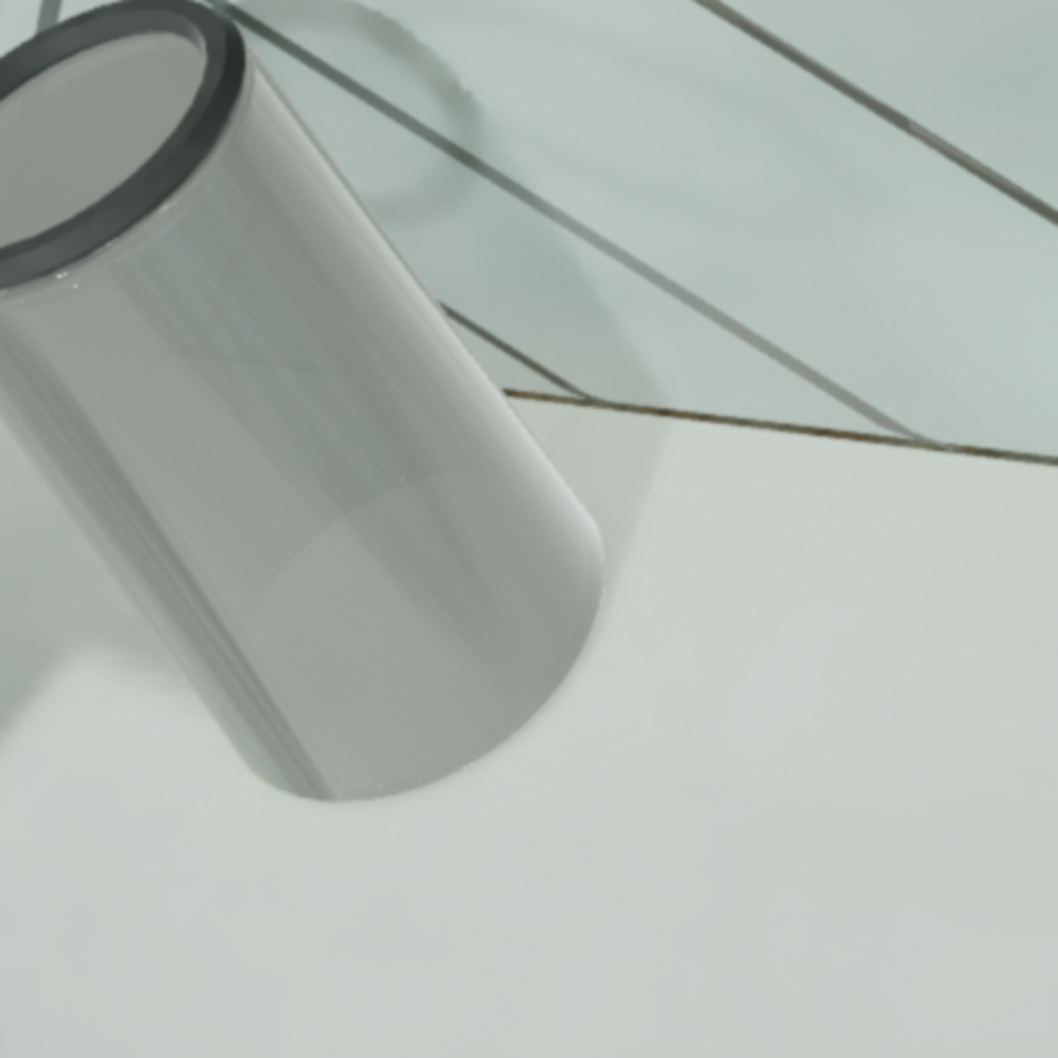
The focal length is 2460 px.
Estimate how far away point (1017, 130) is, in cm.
30.6
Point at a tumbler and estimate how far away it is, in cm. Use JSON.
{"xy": [229, 271], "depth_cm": 31.5}
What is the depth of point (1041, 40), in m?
0.29
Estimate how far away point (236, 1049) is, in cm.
34.7
